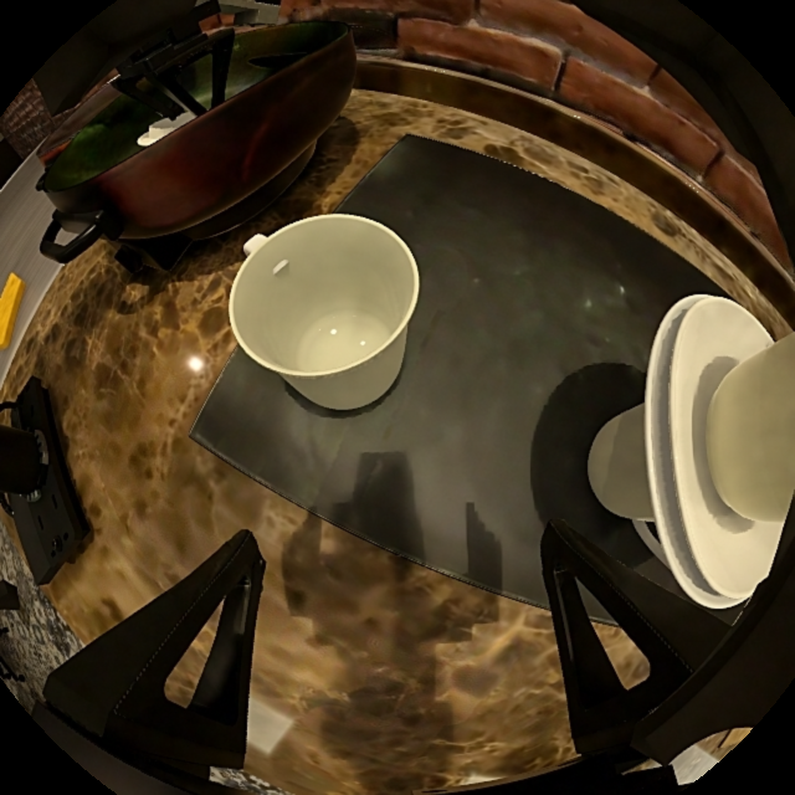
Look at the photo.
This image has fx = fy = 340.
Operator: aligned with the white mug at (333, 322) within 3 centimetres? Reply YES or NO.
Robot: NO.
Operator: Do I correct left or right to get aligned with the spot at (487, 487)? Reply in plain English.
Robot: Hmm, right.
Operator: Compare the spot at (172, 426) and the spot at (621, 467): which is nearer the fingertips? Reply in plain English.
Robot: My pick is the spot at (621, 467).
Operator: how far ahead of the gripper tips is the white mug at (333, 322) along its axis
Reply in plain English.
Robot: 16.9 centimetres along the approach axis.
Operator: How far does the TCP still need to travel forward to reach the level of the spot at (487, 487)? Reply in plain English.
Robot: The spot at (487, 487) is 9.4 centimetres ahead.
